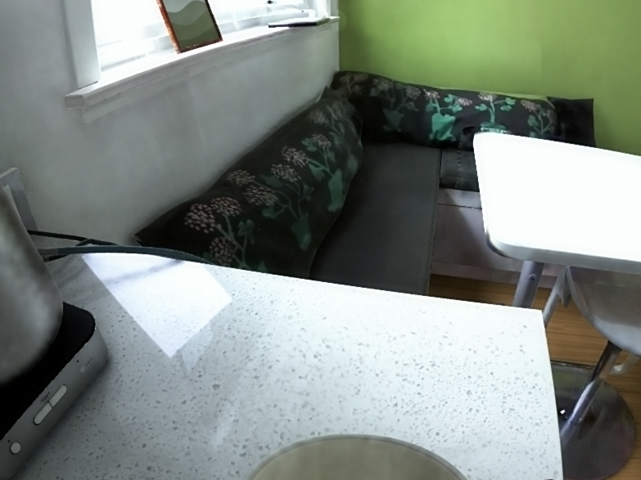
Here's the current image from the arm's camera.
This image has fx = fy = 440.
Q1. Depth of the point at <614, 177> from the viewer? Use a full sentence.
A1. Seen from the camera, the point at <614, 177> lies at a depth of 1072 millimetres.

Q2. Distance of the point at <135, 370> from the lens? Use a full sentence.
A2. In camera coordinates, the point at <135, 370> has a depth of 329 millimetres.

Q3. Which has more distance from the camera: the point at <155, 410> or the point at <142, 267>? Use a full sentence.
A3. Ranking the point at <142, 267> and the point at <155, 410> by depth, the farther comes out as the point at <142, 267>.

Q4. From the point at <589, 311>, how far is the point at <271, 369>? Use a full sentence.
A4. Measured point to point, the point at <589, 311> and the point at <271, 369> are 843 millimetres apart.

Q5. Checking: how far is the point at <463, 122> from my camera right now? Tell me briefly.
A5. The point at <463, 122> is at a depth of 1745 millimetres.

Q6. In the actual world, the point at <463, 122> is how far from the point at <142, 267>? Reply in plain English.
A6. Straight-line distance, the point at <463, 122> to the point at <142, 267>: 1614 millimetres.

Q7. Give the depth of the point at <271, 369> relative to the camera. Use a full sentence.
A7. The z-distance from the camera to the point at <271, 369> is 332 millimetres.

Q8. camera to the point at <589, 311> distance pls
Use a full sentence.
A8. In this image, the depth of the point at <589, 311> is roughly 859 millimetres.

